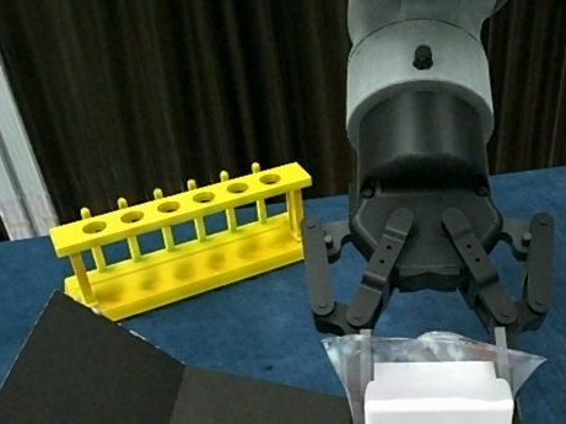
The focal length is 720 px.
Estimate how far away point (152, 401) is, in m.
0.39
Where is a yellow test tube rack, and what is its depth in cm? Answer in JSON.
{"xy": [269, 245], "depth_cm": 71.0}
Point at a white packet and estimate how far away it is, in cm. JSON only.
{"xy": [419, 387], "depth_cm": 33.0}
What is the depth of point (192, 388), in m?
0.42
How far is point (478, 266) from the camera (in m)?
0.37
